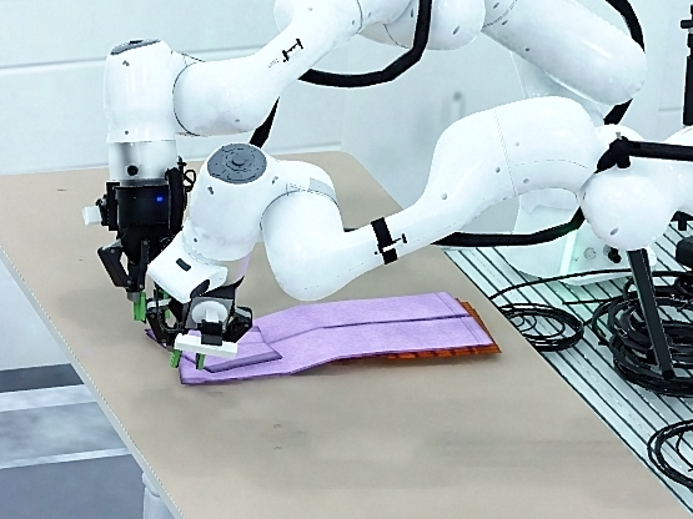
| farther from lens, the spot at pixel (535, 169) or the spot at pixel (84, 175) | The spot at pixel (84, 175) |
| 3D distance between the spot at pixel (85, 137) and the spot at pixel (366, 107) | 0.54 m |
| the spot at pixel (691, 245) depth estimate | 5.08 m |
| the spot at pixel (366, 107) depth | 6.40 m |
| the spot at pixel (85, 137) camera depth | 6.21 m |
